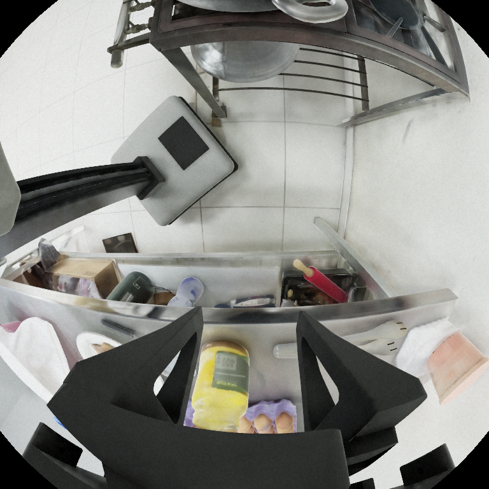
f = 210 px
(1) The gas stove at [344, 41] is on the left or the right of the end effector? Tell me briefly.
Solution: The gas stove at [344, 41]? right.
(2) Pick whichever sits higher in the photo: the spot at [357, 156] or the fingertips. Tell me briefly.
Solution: The spot at [357, 156] is higher in the photo.
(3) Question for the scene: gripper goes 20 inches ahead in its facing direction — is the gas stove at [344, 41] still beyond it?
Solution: nope
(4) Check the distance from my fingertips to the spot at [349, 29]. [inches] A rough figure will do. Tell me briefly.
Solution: Estimated at 17 inches.
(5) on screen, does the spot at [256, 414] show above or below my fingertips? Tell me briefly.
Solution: In the 2D image, the spot at [256, 414] is below the fingertips.
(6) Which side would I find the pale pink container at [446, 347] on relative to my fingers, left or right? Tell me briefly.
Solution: Right, no doubt.
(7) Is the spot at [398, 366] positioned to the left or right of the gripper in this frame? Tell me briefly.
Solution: Right.
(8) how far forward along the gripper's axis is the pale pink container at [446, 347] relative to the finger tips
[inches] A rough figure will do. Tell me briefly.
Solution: 3 inches in the pointing direction.
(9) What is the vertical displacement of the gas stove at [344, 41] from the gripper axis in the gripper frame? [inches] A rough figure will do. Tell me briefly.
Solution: 12 inches up relative to the gripper axis.
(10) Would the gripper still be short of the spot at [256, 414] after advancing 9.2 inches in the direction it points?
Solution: nope
